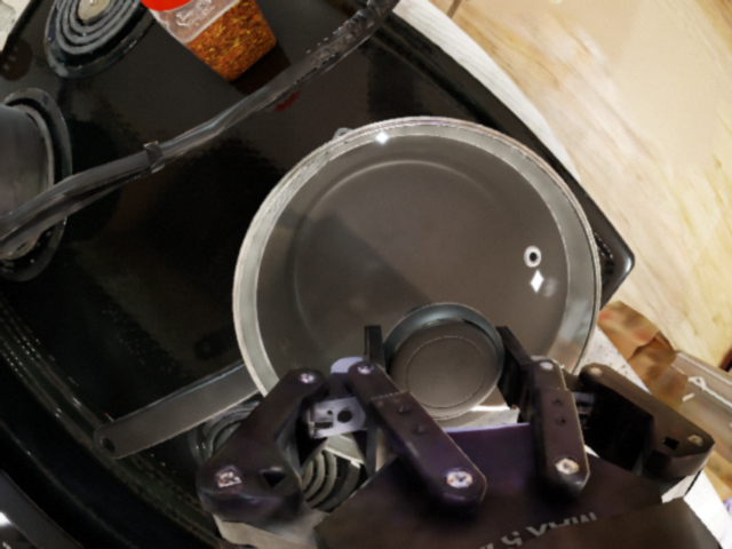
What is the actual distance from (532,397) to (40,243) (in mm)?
526

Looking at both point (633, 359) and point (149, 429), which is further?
point (633, 359)

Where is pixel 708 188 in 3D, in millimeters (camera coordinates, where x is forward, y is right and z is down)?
(1157, 1545, -389)

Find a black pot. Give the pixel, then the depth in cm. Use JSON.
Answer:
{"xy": [132, 436], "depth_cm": 22.5}

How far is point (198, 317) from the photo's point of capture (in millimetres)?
325

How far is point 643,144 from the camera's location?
3.726 ft

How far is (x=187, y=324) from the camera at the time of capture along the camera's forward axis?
32.6 centimetres

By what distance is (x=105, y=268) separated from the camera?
1.039 ft

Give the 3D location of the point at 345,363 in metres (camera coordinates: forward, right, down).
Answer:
(0.133, -0.007, 0.032)

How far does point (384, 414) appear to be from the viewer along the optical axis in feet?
0.295

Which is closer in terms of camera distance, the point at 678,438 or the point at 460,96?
the point at 678,438

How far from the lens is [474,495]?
62 mm

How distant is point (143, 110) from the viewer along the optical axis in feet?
0.948

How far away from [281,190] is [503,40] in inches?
51.60

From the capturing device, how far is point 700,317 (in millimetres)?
1266

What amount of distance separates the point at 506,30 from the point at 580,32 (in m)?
0.328

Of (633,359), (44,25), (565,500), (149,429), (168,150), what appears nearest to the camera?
(565,500)

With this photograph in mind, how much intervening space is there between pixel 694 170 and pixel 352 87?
1.707 metres
